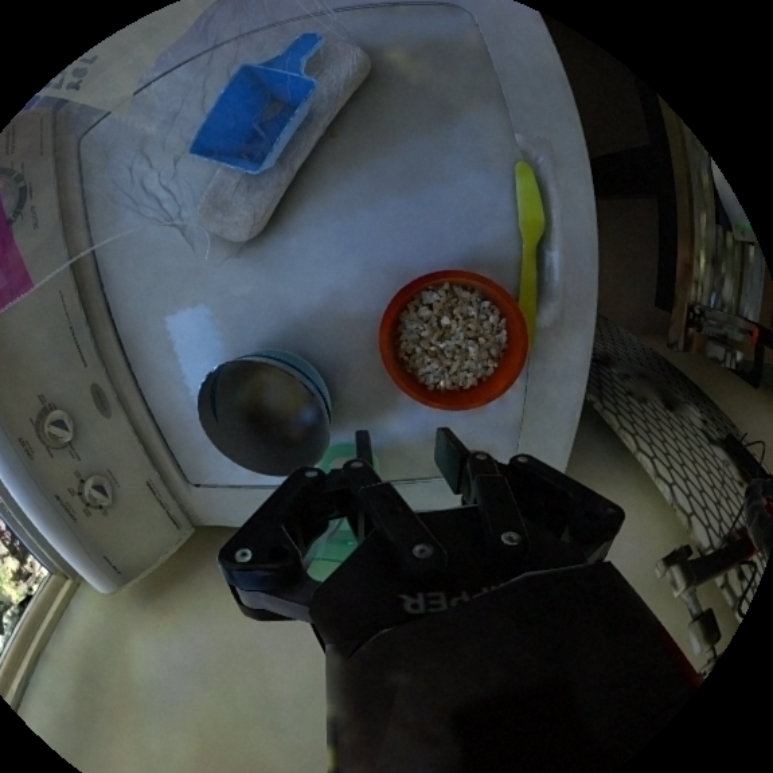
Q1. How far must you still advance to be level with the oats seen at (444,338)? [mm] Reply in plain English.
A1. 76 mm or so.

Q2. How far must you still advance to be level with the small washer knob seen at (55,425)? [mm] Reply in plain English.
A2. 65 mm or so.

Q3. How far must you still advance to be level with the blue bowl seen at (297,363)? [mm] Reply in plain English.
A3. 83 mm or so.

Q4. How far must you still advance to be level with the long yellow-green utensil seen at (531,223)? [mm] Reply in plain English.
A4. 70 mm or so.

